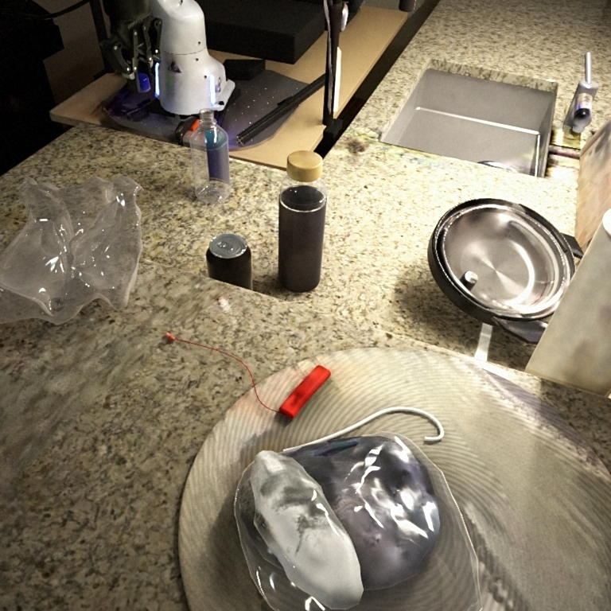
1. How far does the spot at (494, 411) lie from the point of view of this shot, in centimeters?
61.3
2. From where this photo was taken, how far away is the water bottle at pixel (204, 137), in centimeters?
98.3
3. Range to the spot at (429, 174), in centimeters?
119.1
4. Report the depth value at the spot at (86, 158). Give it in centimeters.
117.7
